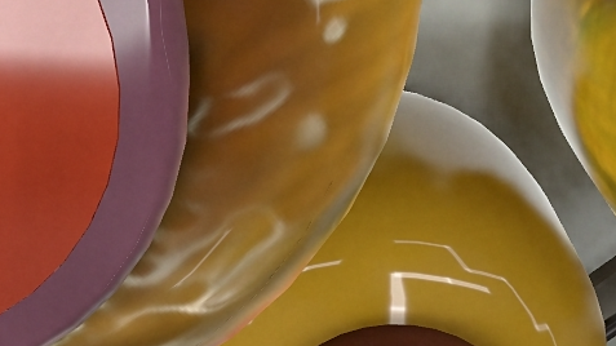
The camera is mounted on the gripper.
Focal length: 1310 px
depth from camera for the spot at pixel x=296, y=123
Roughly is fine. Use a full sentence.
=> The spot at pixel x=296, y=123 lies at roughly 6 in from the camera.
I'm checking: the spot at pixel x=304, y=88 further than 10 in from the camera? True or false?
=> False
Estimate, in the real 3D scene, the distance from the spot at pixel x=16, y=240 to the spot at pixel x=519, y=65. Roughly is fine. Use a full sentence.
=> In the real scene, the spot at pixel x=16, y=240 and the spot at pixel x=519, y=65 are separated by 12 in, point to point.
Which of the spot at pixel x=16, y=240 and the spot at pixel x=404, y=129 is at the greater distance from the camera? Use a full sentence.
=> Comparing how far the spot at pixel x=16, y=240 and the spot at pixel x=404, y=129 are from the camera, the farther is the spot at pixel x=404, y=129.
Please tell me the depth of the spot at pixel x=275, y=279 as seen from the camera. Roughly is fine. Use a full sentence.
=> The distance from the camera to the spot at pixel x=275, y=279 comes out to 7 in.
